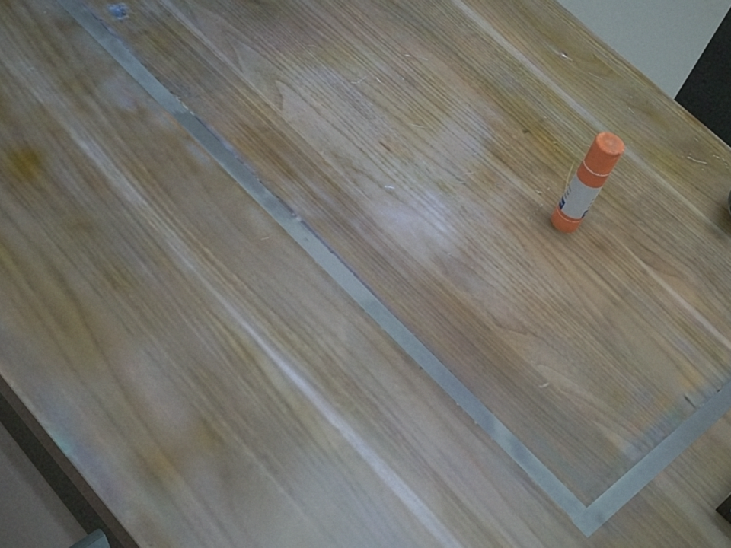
nearer item, the orange glue stick near (x=579, y=190) vs the spot at pixel (x=373, y=26): The orange glue stick near (x=579, y=190).
the spot at pixel (x=241, y=526) range from camera: 0.78 meters.
real distance the orange glue stick near (x=579, y=190) to the spot at pixel (x=272, y=29): 0.34 meters.
the spot at pixel (x=17, y=131) depth (from camera): 0.95 meters.
real distance the spot at pixel (x=241, y=526) to the spot at pixel (x=665, y=369): 0.39 meters.
farther from camera (the spot at pixel (x=670, y=177) vs the spot at pixel (x=665, y=369)): The spot at pixel (x=670, y=177).
